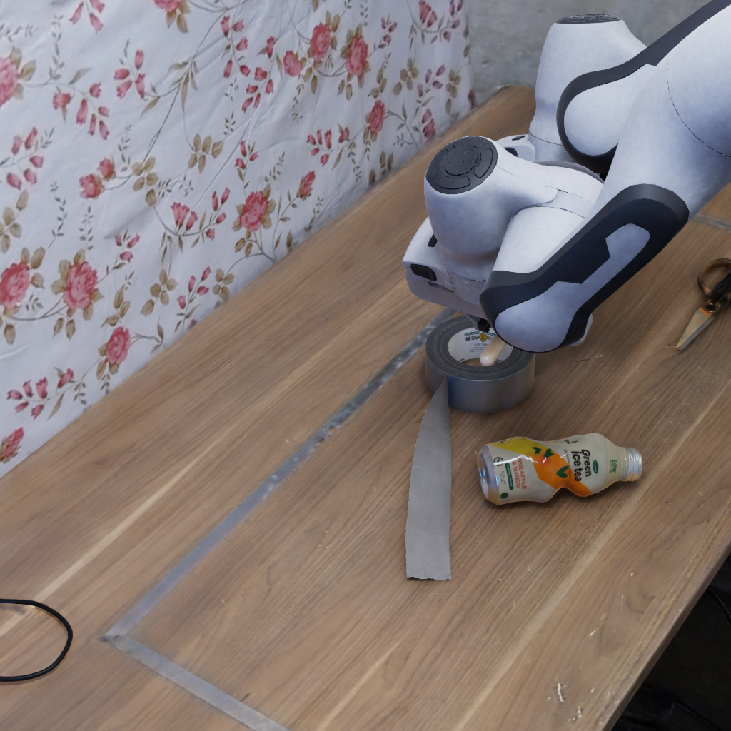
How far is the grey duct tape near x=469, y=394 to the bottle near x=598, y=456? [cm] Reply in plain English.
The direct distance between the grey duct tape near x=469, y=394 and the bottle near x=598, y=456 works out to 20 centimetres.
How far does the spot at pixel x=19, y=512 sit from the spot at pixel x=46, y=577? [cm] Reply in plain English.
distance from the spot at pixel x=46, y=577 to the spot at pixel x=19, y=512 is roughly 11 centimetres
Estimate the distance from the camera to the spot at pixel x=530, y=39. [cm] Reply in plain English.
The scene depth at the spot at pixel x=530, y=39 is 226 centimetres.
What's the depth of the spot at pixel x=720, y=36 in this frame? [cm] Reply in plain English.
The distance from the camera to the spot at pixel x=720, y=36 comes out to 101 centimetres.
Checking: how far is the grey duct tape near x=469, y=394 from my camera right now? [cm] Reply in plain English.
Relative to the camera, the grey duct tape near x=469, y=394 sits at a depth of 164 centimetres.
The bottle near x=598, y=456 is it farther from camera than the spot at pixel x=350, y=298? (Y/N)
N
